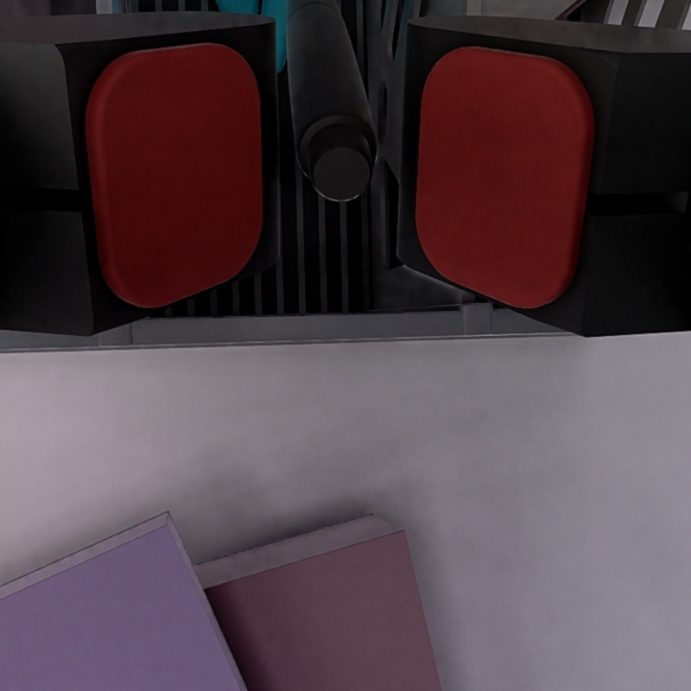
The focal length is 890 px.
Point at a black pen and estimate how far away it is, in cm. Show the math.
Location: (333, 69)
Edge pixels: (290, 103), (366, 95)
Apparent size = √((366 − 290)² + (103 − 95)²) = 76 px
Physical size ≈ 1.4 cm
Depth = focal length × physical size ÷ apparent size = 890 × 1.4 ÷ 76 = 16.4 cm
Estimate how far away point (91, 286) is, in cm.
11.7
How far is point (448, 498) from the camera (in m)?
0.302
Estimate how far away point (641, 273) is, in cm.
12.0
